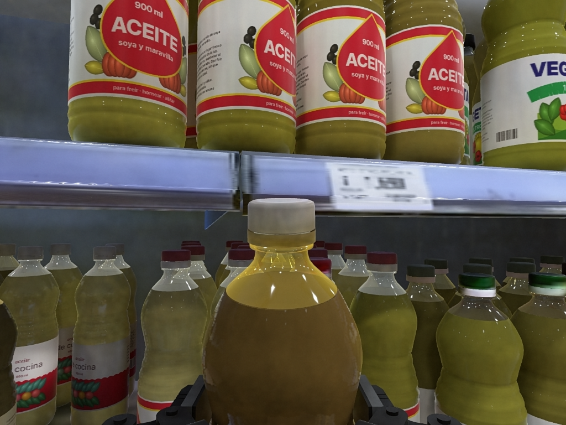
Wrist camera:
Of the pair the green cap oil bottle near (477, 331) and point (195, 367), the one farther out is point (195, 367).
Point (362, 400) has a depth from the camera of 155 mm.
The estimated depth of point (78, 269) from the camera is 598 mm.
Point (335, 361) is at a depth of 135 mm.
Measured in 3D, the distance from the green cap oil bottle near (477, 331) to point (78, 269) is 614 mm.
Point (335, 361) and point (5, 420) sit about 345 mm from each other.
